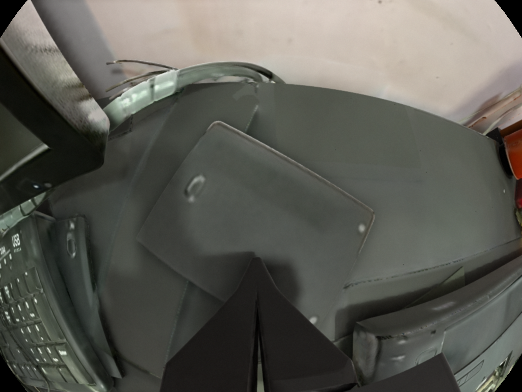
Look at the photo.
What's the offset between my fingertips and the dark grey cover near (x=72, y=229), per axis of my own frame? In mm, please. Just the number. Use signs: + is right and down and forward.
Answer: (-134, -11, +10)
